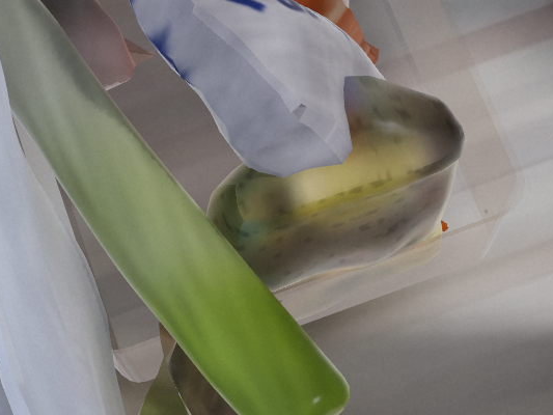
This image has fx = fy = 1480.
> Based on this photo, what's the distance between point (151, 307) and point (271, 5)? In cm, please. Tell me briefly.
Roughly 8.8 cm.
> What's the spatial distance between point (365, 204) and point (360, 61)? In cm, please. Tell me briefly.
Straight line: 4.0 cm.
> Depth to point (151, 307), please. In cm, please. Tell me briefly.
40.3 cm.
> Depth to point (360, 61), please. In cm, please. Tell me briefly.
Its depth is about 41.2 cm.
